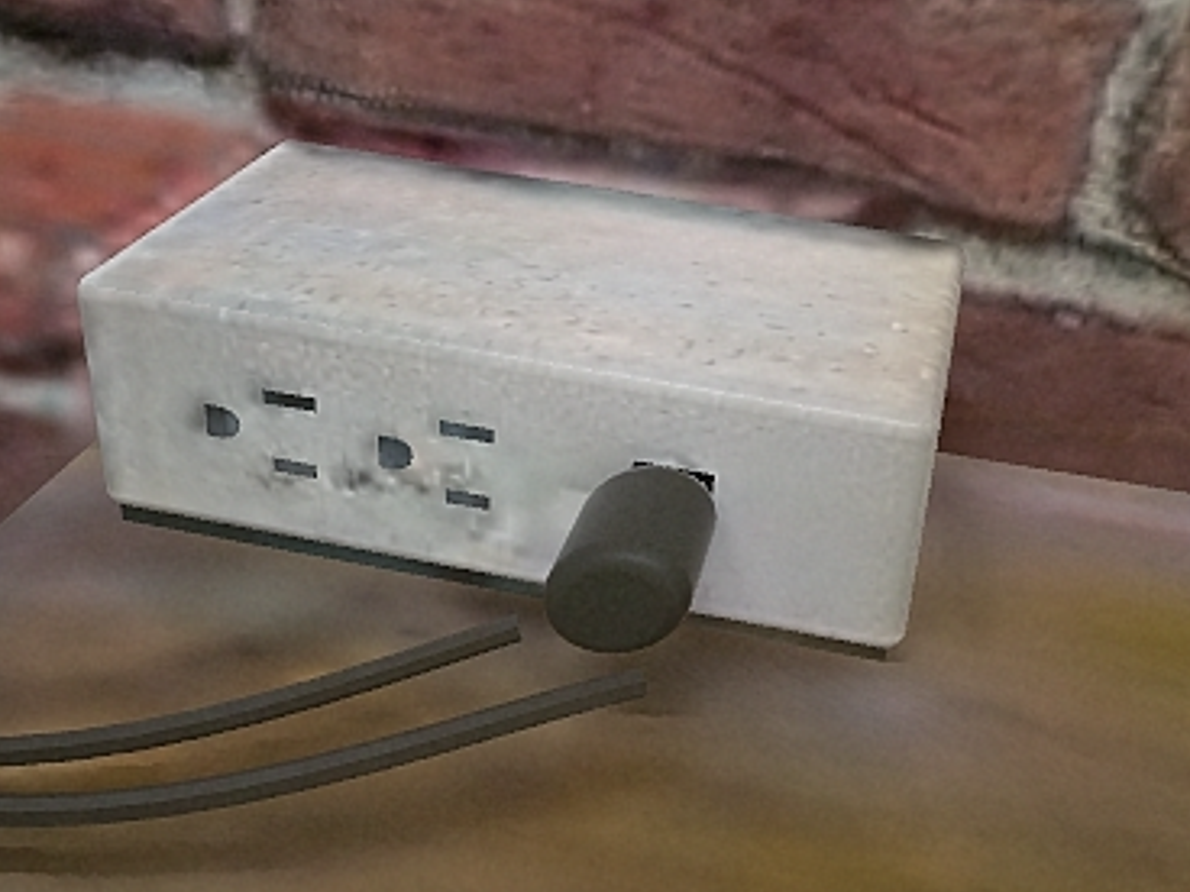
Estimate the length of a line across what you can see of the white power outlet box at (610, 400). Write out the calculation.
Real size ≈ 13.6 cm
Edge pixels: (81, 312), (933, 454)
Size in the image = √((933 - 81)² + (454 - 312)²) = 864 px
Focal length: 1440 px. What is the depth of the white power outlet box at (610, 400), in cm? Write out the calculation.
Distance from the camera = focal length × real size / size in the image = 1440 × 13.6 / 864 = 22.7 cm
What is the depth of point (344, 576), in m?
0.242
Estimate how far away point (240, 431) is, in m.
0.235
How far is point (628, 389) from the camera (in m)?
0.218
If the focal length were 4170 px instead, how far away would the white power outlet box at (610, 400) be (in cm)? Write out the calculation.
Distance from the camera = focal length × real size / size in the image = 4170 × 13.6 / 864 = 65.6 cm
